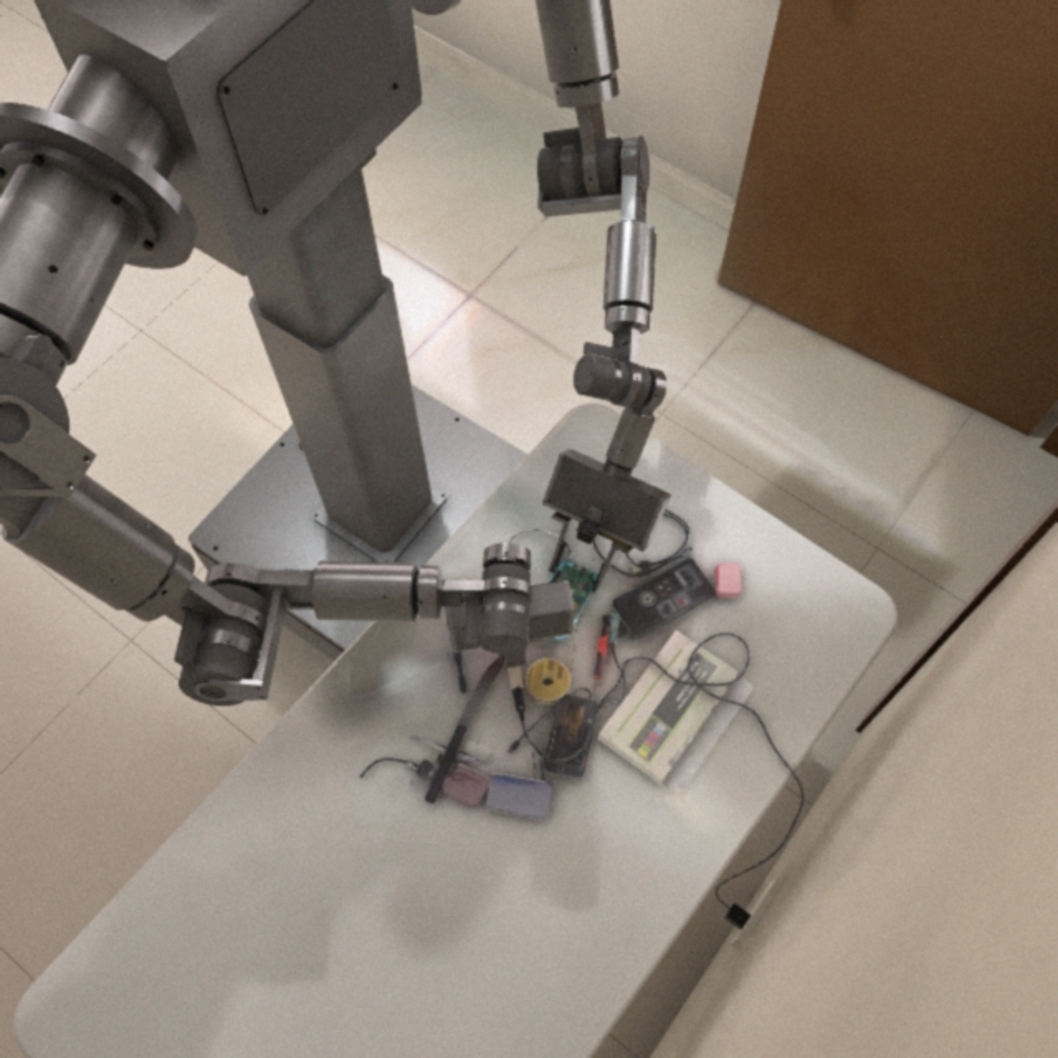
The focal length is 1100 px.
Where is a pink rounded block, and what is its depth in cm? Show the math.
Pixel: (467, 781)
Edges: (448, 776), (484, 796)
Span in the image = √((484 − 448)² + (796 − 776)²) = 41 px
Actual span ≈ 5.7 cm
Depth = focal length × actual span ÷ span in the image = 1100 × 5.7 ÷ 41 = 152.9 cm
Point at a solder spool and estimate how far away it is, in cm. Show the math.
Pixel: (536, 671)
Edges: (548, 657), (548, 705)
Span in the image = 705 − 657 = 48 px
Actual span ≈ 6.8 cm
Depth = focal length × actual span ÷ span in the image = 1100 × 6.8 ÷ 48 = 155.8 cm
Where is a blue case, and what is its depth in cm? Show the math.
Pixel: (519, 791)
Edges: (489, 790), (550, 801)
Span in the image = √((550 − 489)² + (801 − 790)²) = 62 px
Actual span ≈ 8.4 cm
Depth = focal length × actual span ÷ span in the image = 1100 × 8.4 ÷ 62 = 149.0 cm
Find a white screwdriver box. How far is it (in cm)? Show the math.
Pixel: (660, 723)
Edges: (637, 766), (694, 684)
Span in the image = √((694 − 637)² + (766 − 684)²) = 100 px
Actual span ≈ 14.4 cm
Depth = focal length × actual span ÷ span in the image = 1100 × 14.4 ÷ 100 = 158.4 cm
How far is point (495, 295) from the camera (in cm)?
282.2
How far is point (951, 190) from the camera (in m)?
2.204
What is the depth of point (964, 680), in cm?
127.9
